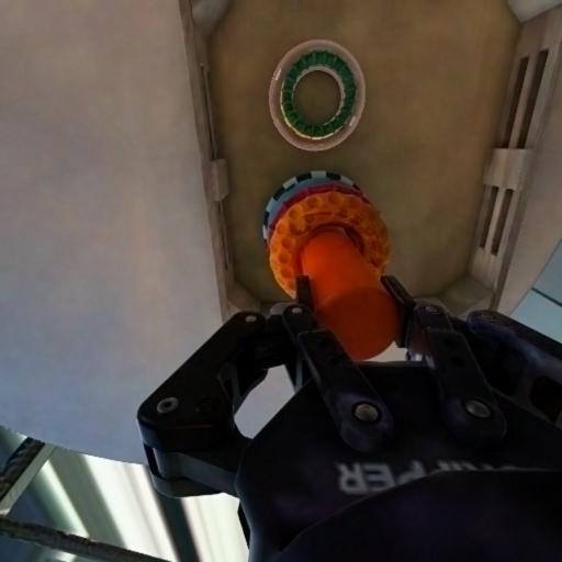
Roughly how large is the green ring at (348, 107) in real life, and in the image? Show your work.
True size ~ 6.0 cm
Opposite edges: (282, 93), (355, 93)
Apparent size = 355 - 282 = 73 px
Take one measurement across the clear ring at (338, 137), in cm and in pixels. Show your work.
True size ~ 8.2 cm
Opposite edges: (269, 95), (365, 95)
Apparent size = 365 - 269 = 96 px
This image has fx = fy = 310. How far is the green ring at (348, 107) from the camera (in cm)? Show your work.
Distance = focal length * true size / apparent size = 310 * 6.0 / 73 = 25.5 cm
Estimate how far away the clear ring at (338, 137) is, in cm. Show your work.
Distance = focal length * true size / apparent size = 310 * 8.2 / 96 = 26.5 cm
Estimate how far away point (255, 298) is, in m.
0.362
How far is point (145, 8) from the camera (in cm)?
26.0
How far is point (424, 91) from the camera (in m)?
0.279
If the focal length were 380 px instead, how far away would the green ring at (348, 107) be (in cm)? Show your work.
Distance = focal length * true size / apparent size = 380 * 6.0 / 73 = 31.2 cm
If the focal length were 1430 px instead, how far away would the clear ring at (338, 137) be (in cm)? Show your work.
Distance = focal length * true size / apparent size = 1430 * 8.2 / 96 = 122.1 cm
